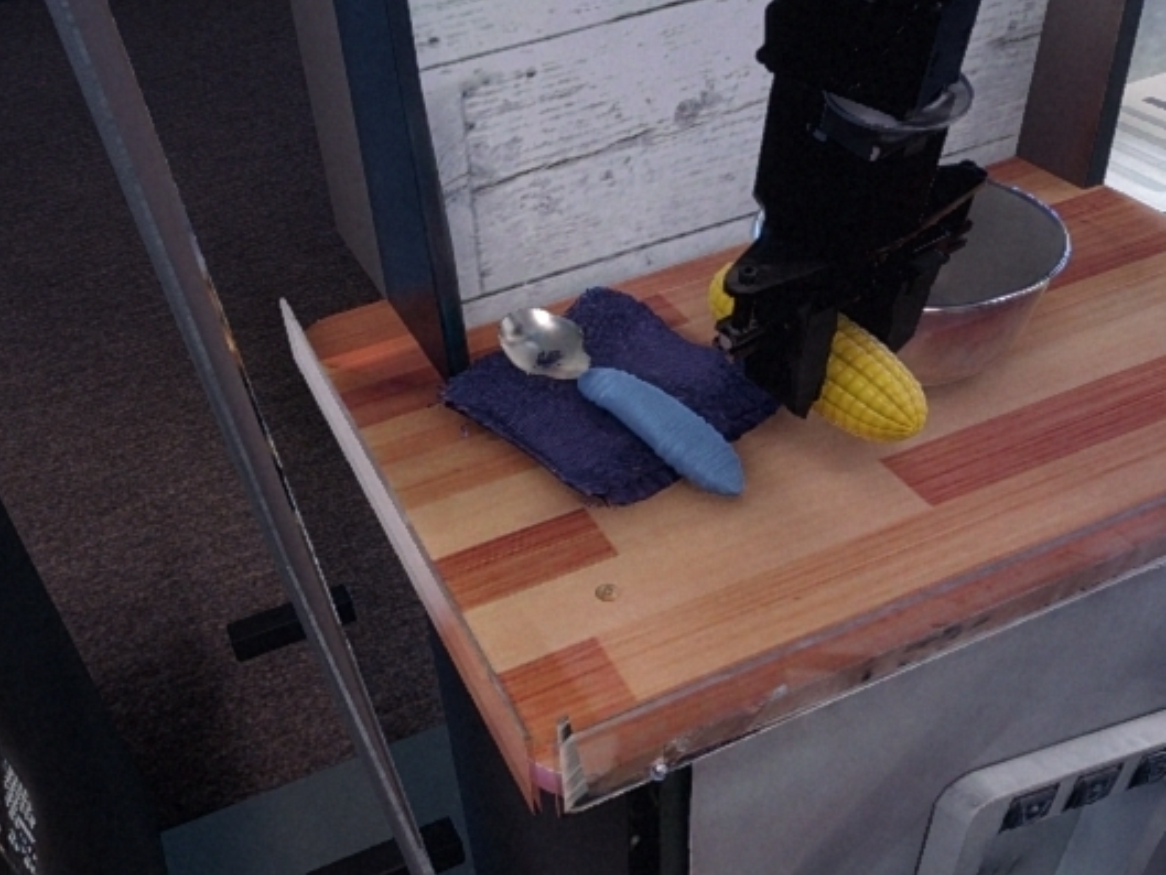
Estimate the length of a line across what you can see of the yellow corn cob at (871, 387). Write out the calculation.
Physical size ≈ 2.9 cm
Edge pixels: (850, 431), (890, 351)
Size in the image = √((890 − 850)² + (431 − 351)²) = 89 px
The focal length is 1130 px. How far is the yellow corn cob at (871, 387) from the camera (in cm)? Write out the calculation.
Depth = focal length × physical size ÷ size in the image = 1130 × 2.9 ÷ 89 = 36.8 cm
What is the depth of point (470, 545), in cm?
40.6
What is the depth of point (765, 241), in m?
0.34
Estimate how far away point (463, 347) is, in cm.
46.7
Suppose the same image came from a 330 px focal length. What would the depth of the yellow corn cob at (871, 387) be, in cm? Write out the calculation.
Depth = focal length × physical size ÷ size in the image = 330 × 2.9 ÷ 89 = 10.8 cm
